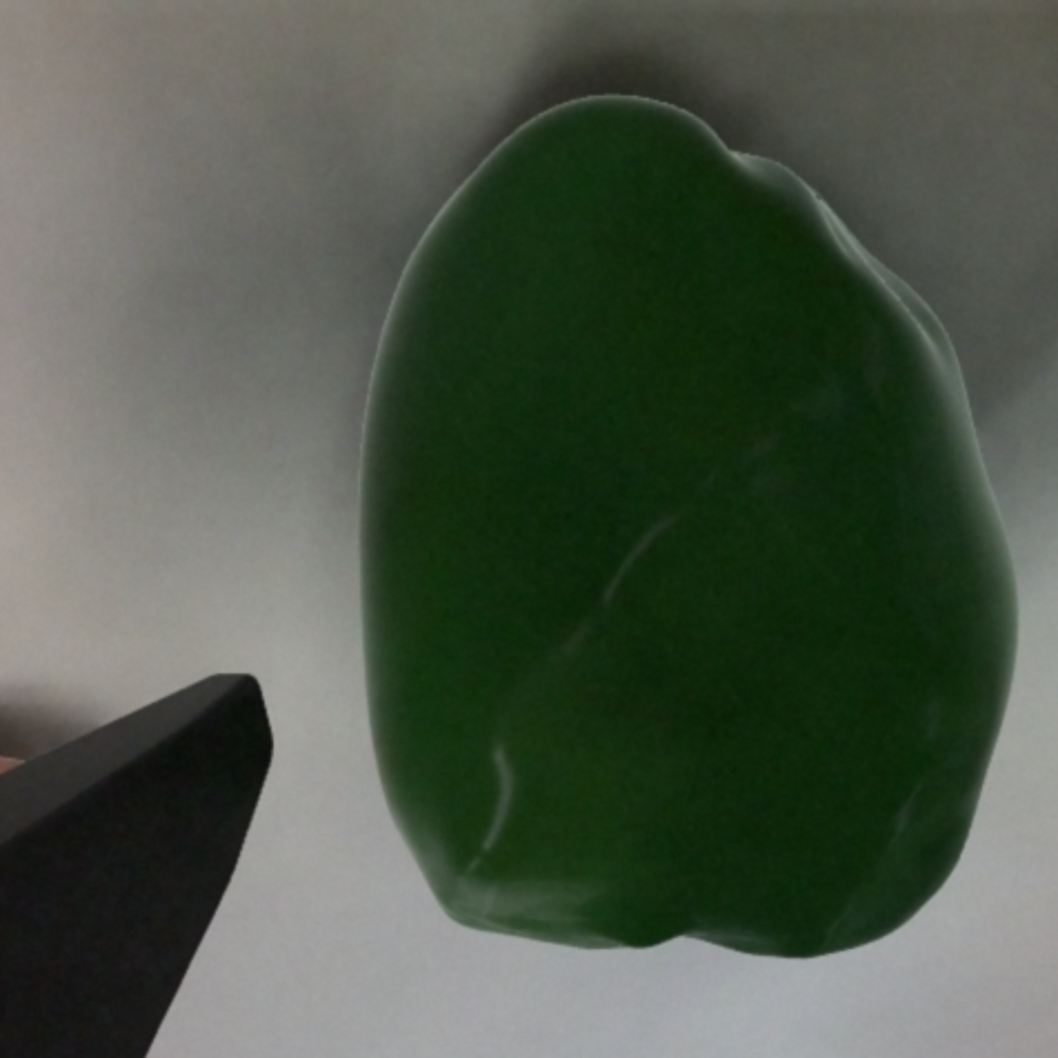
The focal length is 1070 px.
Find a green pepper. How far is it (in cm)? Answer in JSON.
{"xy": [619, 687], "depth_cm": 9.9}
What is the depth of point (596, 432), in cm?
9.3
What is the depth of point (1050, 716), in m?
0.225
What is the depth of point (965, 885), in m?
0.264
